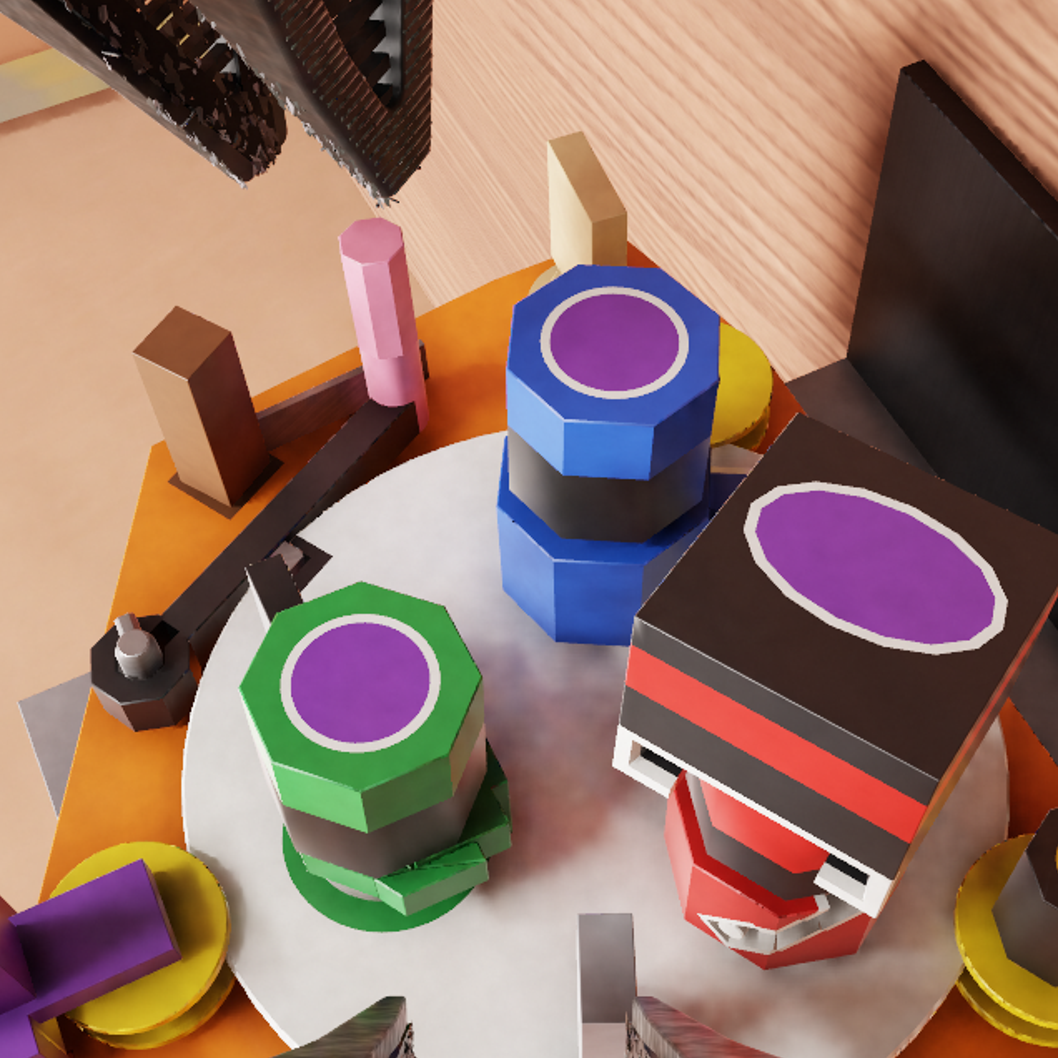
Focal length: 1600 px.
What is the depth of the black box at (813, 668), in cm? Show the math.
Real size ≈ 5.1 cm
Edge pixels: (738, 799), (928, 473)
Size in pixels = √((928 − 738)² + (799 − 473)²) = 377 px
Depth = focal length × real size / size in pixels = 1600 × 5.1 / 377 = 21.6 cm
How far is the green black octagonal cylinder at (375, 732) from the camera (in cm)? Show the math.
Real size ≈ 4.5 cm
Edge pixels: (322, 595), (424, 858)
Size in pixels = √((424 − 322)² + (858 − 595)²) = 282 px
Depth = focal length × real size / size in pixels = 1600 × 4.5 / 282 = 25.5 cm
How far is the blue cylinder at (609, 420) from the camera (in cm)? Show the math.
Real size ≈ 4.6 cm
Edge pixels: (603, 540), (618, 266)
Size in pixels = √((618 − 603)² + (540 − 266)²) = 274 px
Depth = focal length × real size / size in pixels = 1600 × 4.6 / 274 = 26.9 cm
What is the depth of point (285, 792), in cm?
24.0
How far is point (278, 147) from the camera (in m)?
0.293
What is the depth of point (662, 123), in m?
0.477
